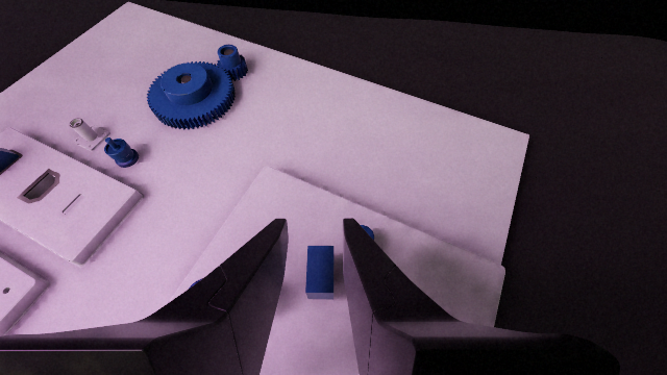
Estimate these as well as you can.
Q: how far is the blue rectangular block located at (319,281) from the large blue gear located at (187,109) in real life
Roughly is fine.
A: That's roughly 16 cm.
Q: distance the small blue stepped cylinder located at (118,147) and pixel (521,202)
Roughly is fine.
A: Best guess: 27 cm.
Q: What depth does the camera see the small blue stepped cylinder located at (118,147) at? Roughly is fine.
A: 20 cm from the camera.
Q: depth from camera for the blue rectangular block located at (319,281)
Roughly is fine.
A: Approximately 13 cm.
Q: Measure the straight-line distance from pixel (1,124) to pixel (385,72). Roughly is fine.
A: Close to 30 cm.
